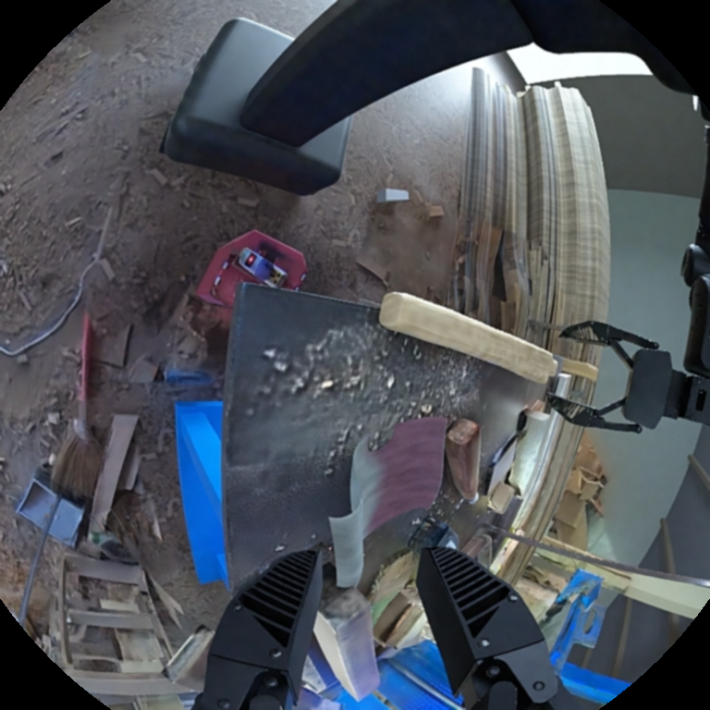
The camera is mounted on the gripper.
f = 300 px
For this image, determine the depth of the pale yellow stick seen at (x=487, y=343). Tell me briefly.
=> About 234mm.
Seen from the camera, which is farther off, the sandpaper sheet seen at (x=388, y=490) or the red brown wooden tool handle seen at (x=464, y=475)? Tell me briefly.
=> The red brown wooden tool handle is the farther one.
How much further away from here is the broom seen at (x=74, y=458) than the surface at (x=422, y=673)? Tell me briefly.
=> Just about 92mm.
